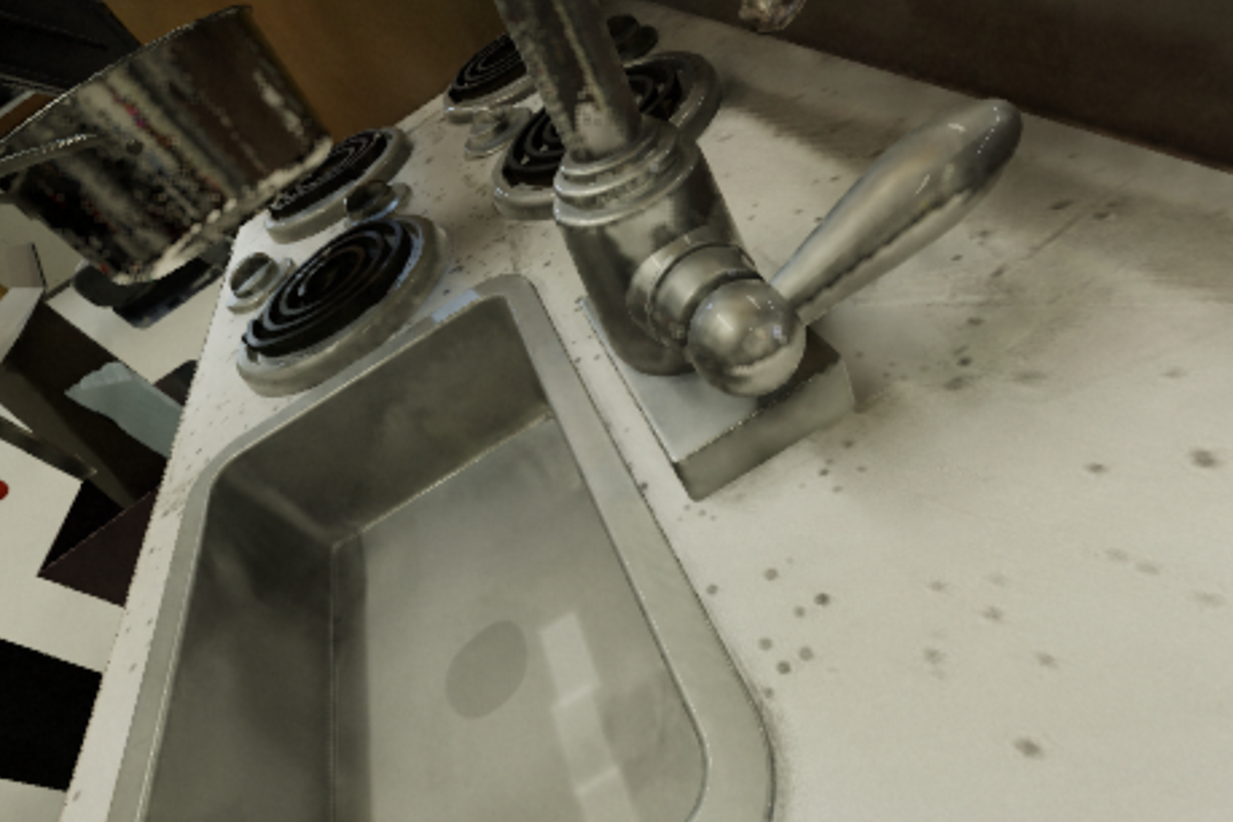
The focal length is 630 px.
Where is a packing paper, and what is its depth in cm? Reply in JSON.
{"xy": [151, 404], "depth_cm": 98.5}
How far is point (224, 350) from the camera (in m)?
0.390
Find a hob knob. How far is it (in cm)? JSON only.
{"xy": [245, 278], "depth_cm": 41.7}
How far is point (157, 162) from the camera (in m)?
0.230
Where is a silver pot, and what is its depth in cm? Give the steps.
Location: (138, 186)
Endpoints: (47, 228), (289, 73)
Size in pixels = √((289 - 47)² + (228 - 73)²) = 287 px
True size ≈ 11.3 cm
Depth = focal length · true size / size in pixels = 630 · 11.3 / 287 = 24.8 cm
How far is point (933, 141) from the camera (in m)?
0.119
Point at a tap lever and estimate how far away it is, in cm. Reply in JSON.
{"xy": [721, 339], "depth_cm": 12.7}
